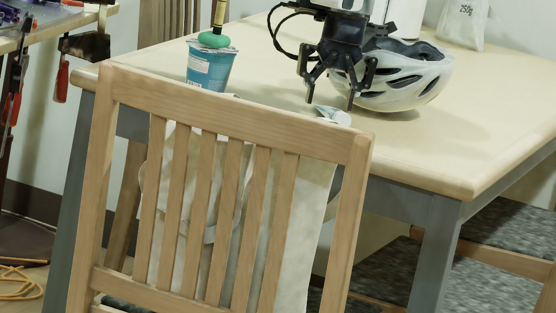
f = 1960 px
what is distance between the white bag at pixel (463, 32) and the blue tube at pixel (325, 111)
1.03 meters
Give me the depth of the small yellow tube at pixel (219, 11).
3.47 meters
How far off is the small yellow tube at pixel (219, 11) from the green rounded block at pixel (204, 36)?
0.05 meters
